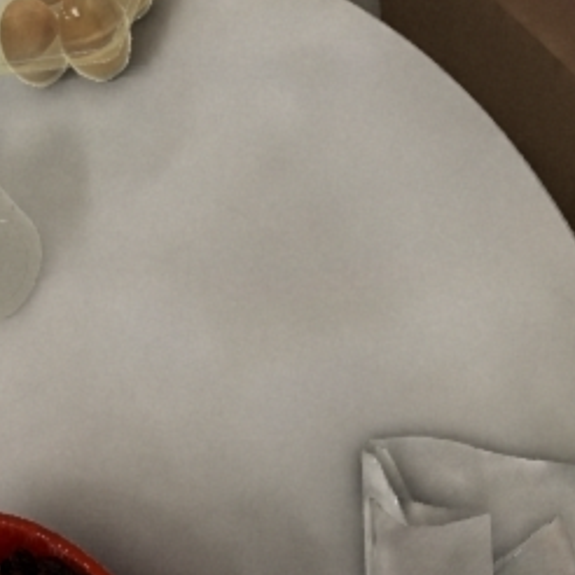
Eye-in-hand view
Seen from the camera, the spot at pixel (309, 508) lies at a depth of 24.1 cm.
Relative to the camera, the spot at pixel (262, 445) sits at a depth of 25.4 cm.
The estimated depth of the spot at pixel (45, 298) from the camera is 30.3 cm.
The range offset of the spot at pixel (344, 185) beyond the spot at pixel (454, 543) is 11.4 cm.
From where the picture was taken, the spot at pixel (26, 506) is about 26.6 cm away.
